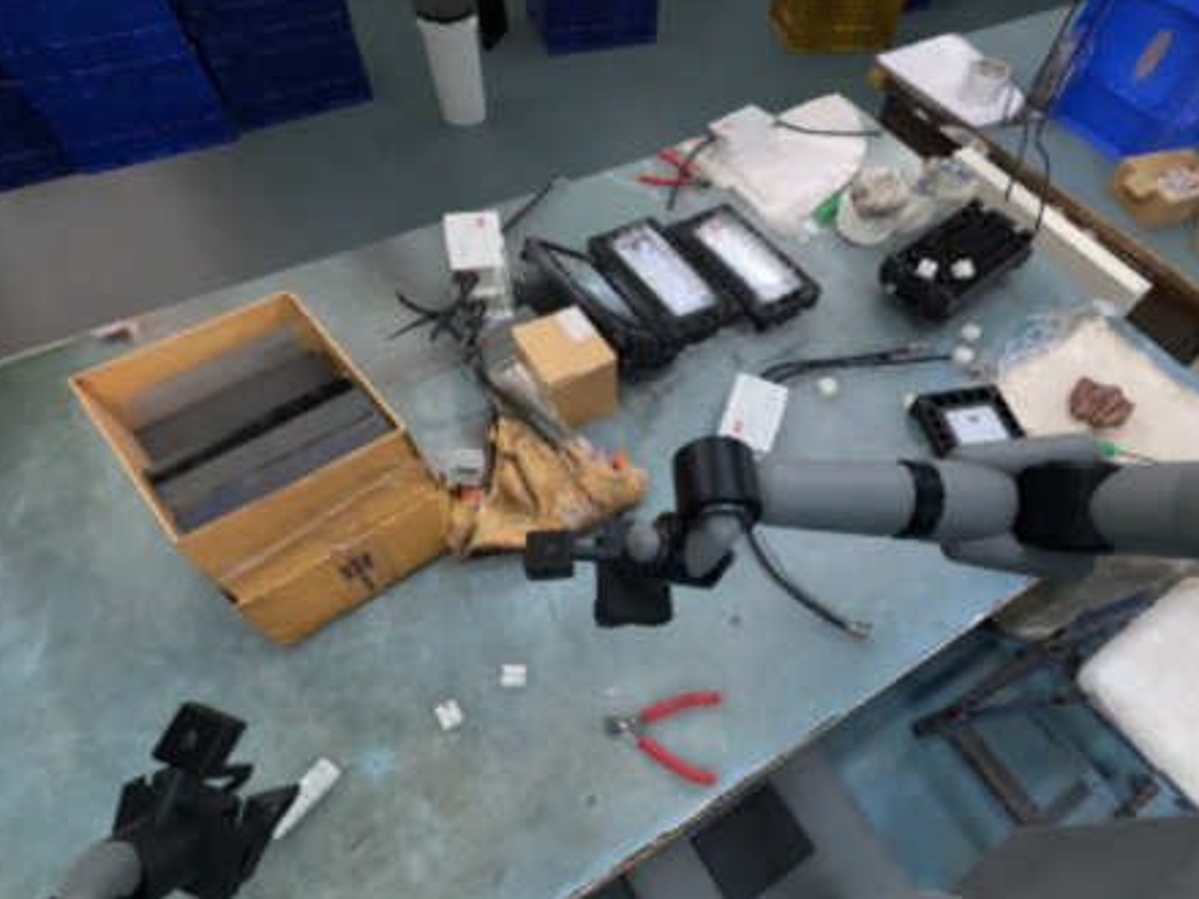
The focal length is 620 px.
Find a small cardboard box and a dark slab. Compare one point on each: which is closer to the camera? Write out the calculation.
Small cardboard box: at (587, 385), depth ≈ 80.4 cm
Dark slab: at (333, 399), depth ≈ 60.1 cm
Depths: 60.1 < 80.4
Closer: dark slab
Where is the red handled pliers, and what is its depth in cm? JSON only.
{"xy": [644, 742], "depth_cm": 66.1}
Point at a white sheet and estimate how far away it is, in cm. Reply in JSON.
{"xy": [821, 167], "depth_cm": 119.3}
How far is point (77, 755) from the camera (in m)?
0.627
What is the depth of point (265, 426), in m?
0.580
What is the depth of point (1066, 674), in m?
1.503
